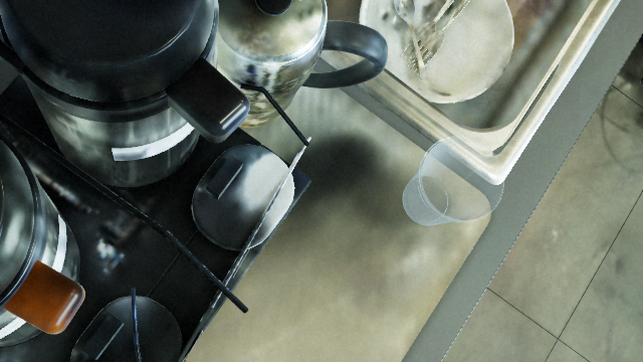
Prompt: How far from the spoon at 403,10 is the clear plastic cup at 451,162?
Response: 12.3 inches

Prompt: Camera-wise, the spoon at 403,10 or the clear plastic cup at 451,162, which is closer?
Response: the clear plastic cup

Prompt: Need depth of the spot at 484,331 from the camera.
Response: 71.5 inches

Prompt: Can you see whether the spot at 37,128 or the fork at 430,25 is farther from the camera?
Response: the fork at 430,25

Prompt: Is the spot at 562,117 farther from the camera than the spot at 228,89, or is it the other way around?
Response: the spot at 562,117

